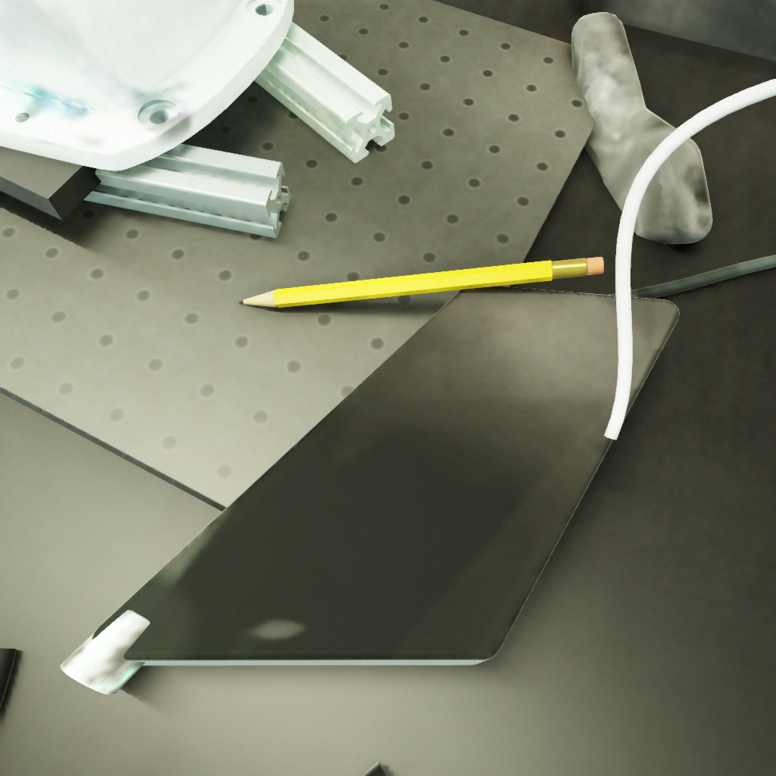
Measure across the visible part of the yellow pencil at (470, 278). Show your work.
Physical size ≈ 14.9 cm
Opposite edges: (238, 301), (603, 265)
Size in pixels = √((603 - 238)² + (301 - 265)²) = 367 px
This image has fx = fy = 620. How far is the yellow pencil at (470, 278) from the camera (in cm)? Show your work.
Depth = focal length · physical size / size in pixels = 620 · 14.9 / 367 = 25.2 cm
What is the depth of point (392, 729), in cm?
20.8
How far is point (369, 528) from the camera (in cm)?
20.9
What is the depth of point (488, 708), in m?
0.211
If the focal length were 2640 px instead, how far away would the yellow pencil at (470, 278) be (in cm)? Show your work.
Depth = focal length · physical size / size in pixels = 2640 · 14.9 / 367 = 107.2 cm
